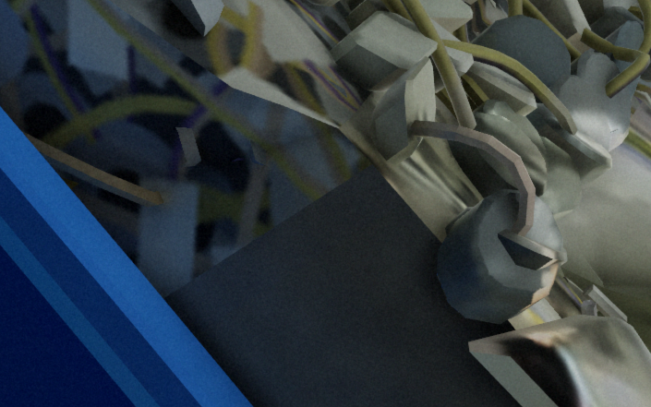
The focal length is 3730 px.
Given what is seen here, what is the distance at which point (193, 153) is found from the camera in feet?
2.275

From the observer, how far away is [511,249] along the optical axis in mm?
675

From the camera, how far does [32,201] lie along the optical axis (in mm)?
671

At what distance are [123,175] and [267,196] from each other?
0.107 feet

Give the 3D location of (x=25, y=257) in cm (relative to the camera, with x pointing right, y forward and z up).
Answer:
(-2.8, 34.9, -0.5)

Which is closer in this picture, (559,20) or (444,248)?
(444,248)

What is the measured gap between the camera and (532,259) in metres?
0.676

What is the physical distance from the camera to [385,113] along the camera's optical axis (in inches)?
26.82

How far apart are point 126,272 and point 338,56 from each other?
6.1 cm

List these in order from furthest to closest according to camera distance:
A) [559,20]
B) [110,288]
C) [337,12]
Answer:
1. [559,20]
2. [337,12]
3. [110,288]

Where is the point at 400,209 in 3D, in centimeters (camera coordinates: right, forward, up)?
(1.4, 67.8, -0.1)

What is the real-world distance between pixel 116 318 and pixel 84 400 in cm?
32.5

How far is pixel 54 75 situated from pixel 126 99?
0.60 inches

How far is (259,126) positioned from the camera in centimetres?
68.4

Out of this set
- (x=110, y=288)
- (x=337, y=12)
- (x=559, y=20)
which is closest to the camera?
(x=110, y=288)

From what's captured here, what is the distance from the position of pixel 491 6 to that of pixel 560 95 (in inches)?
2.83

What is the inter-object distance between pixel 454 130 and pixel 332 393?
56 millimetres

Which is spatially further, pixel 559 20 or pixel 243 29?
pixel 559 20

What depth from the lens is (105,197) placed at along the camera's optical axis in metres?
0.704

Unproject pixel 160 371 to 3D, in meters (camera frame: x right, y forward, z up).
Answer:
(-0.030, 0.674, -0.030)

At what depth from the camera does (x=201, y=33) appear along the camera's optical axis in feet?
2.243

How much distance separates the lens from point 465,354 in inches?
26.90

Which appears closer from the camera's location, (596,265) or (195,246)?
(195,246)
